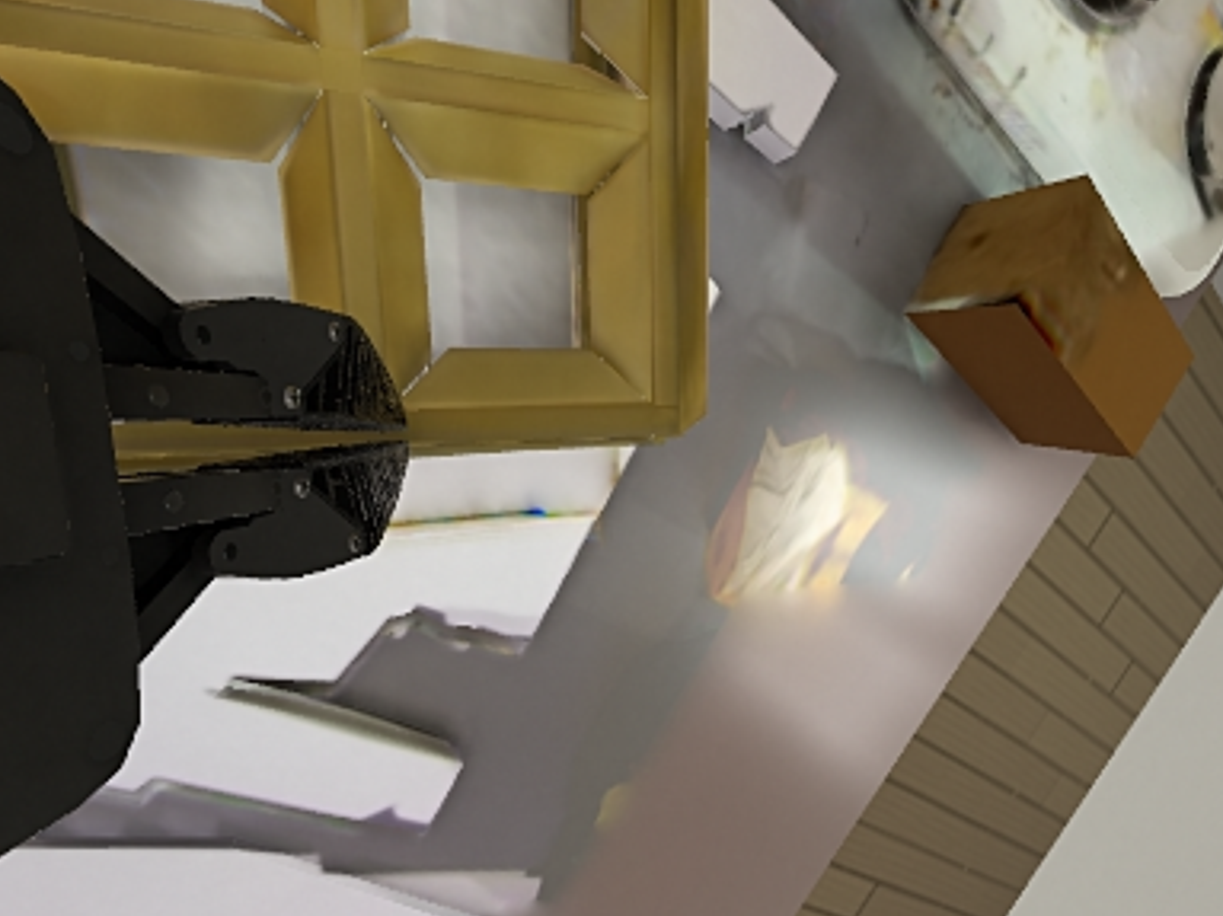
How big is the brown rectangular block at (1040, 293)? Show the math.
Physical span ≈ 19.8 cm
Endpoints: (961, 204), (1155, 423)
Span in pixels = √((1155 − 961)² + (423 − 204)²) = 293 px
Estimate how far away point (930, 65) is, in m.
0.381
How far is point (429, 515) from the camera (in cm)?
32.1
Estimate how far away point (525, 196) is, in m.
0.297
